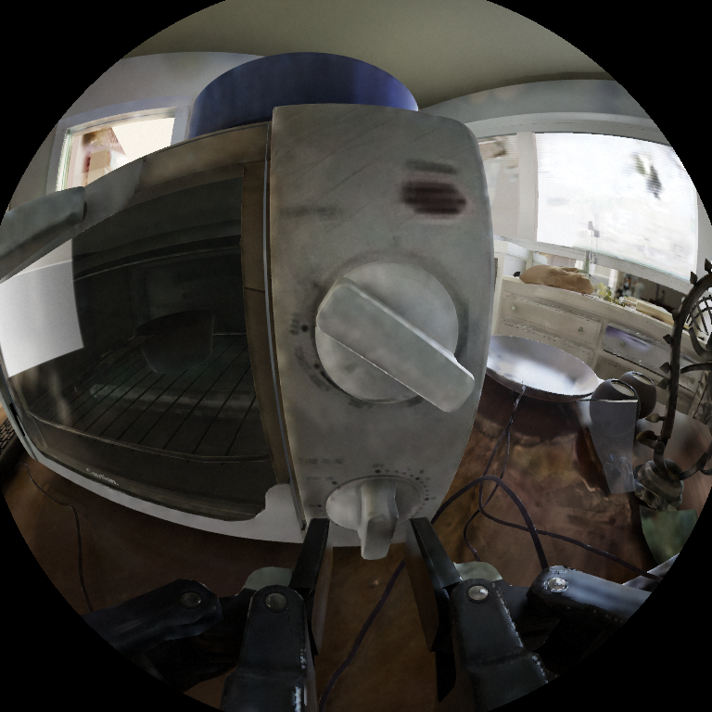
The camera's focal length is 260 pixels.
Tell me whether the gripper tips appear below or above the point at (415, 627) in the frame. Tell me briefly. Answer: In the frame, the gripper tips are above the point at (415, 627).
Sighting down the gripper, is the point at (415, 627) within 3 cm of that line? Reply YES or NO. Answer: NO
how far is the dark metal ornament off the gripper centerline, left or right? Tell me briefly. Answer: 23.3 cm to the right, roughly.
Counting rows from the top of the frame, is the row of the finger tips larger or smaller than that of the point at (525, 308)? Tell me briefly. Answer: The row number is larger for the finger tips.
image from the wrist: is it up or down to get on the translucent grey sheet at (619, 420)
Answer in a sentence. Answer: The gripper should go up.
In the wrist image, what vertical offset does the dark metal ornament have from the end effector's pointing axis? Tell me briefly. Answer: Just 0.1 cm up.
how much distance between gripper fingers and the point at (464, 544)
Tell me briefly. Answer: Roughly 9.7 cm.
